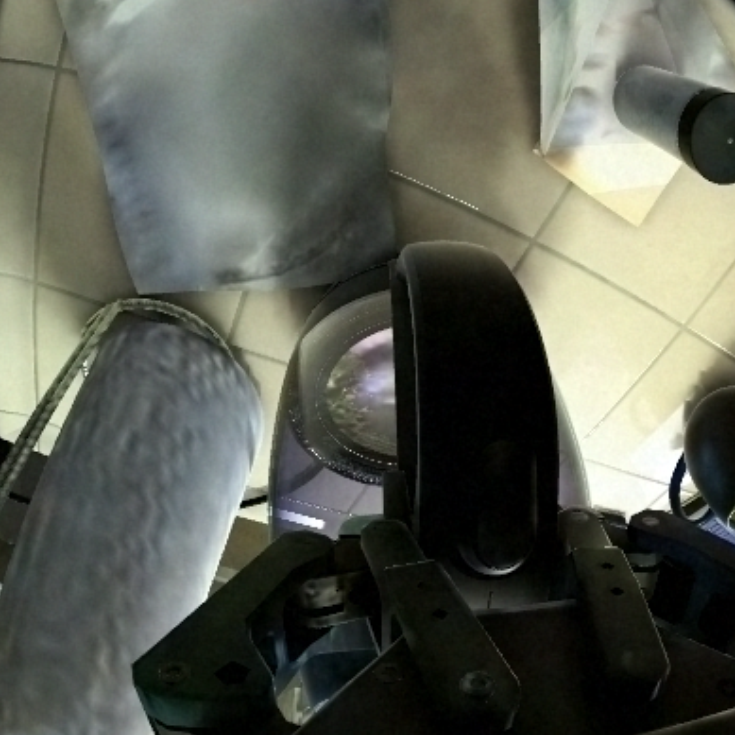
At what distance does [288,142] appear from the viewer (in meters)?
0.263

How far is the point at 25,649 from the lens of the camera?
16.0cm

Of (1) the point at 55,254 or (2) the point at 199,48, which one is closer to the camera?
(2) the point at 199,48

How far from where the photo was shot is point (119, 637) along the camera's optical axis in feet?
0.609

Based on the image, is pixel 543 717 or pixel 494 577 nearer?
pixel 543 717

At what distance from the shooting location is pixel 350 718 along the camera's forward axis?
0.063m

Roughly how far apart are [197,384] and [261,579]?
0.228 m

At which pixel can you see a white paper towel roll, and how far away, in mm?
(131, 452), 248 mm

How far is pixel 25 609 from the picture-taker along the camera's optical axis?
17.4 centimetres

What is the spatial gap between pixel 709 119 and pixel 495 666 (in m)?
0.219

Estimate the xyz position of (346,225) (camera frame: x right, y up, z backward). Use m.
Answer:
(-0.012, 0.082, -0.290)

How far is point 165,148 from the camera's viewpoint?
260 millimetres

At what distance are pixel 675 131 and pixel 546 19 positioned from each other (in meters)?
0.075

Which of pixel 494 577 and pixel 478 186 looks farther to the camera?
pixel 478 186

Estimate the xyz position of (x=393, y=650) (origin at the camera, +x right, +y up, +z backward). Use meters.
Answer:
(0.004, -0.049, -0.079)

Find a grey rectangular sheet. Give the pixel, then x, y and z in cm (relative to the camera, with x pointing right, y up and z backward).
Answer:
(257, 38), at (-5.7, 17.1, -22.5)

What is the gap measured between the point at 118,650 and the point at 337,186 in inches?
10.37

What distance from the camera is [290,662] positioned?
0.319 ft

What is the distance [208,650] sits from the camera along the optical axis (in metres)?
0.074
